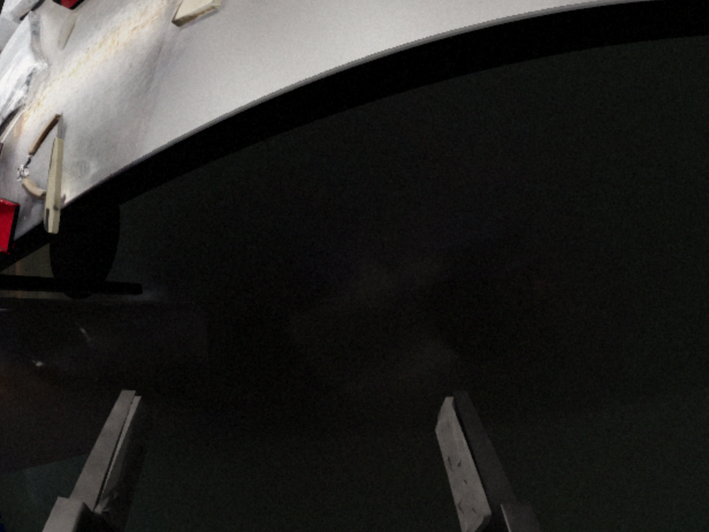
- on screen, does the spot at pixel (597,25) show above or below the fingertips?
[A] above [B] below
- [A]
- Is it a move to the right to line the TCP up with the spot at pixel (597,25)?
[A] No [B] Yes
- [B]
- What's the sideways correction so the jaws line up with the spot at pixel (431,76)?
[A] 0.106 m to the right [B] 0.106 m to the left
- [A]
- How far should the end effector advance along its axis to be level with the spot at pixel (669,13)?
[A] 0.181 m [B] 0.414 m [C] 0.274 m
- [A]
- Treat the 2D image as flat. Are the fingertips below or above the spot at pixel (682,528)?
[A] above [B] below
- [A]
